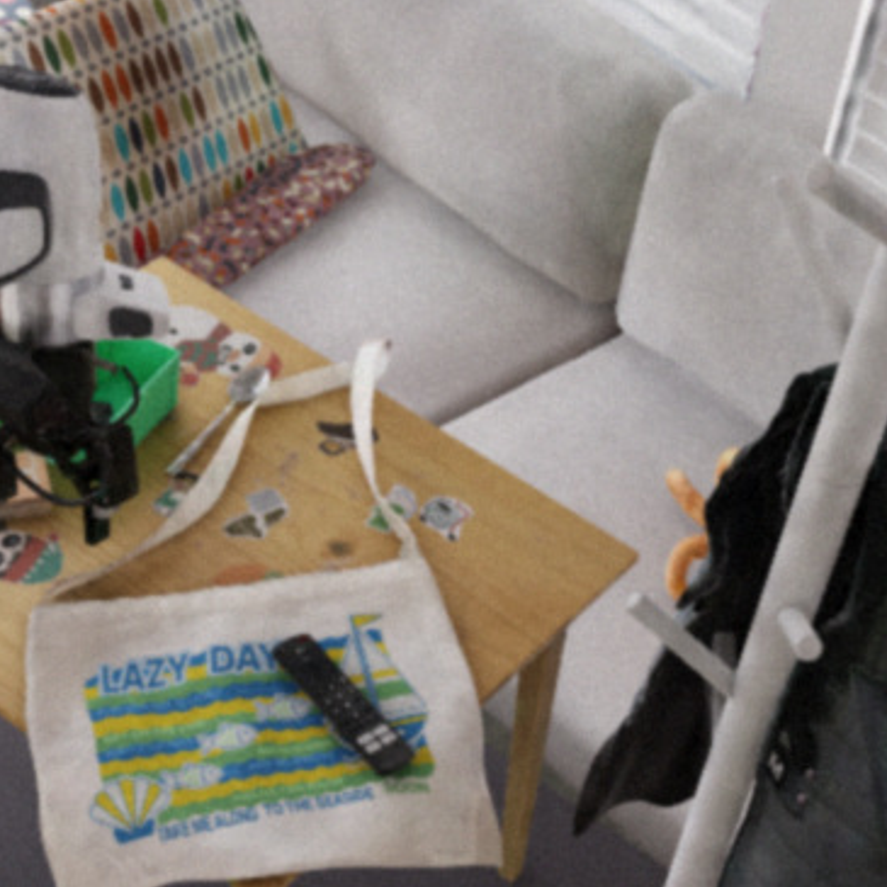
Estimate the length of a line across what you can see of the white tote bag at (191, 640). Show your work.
True span ≈ 34.1 cm
Edge pixels: (27, 667), (442, 600)
Span in the image = sqrt((442 - 27)^2 + (667 - 600)^2) = 420 px
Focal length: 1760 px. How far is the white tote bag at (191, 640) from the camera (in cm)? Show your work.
Distance = focal length * true span / span in the image = 1760 * 34.1 / 420 = 142.9 cm
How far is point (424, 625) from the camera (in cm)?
151.2
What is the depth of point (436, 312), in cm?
259.9
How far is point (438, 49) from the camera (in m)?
2.606
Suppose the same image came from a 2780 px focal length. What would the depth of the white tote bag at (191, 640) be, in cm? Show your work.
Distance = focal length * true span / span in the image = 2780 * 34.1 / 420 = 225.7 cm
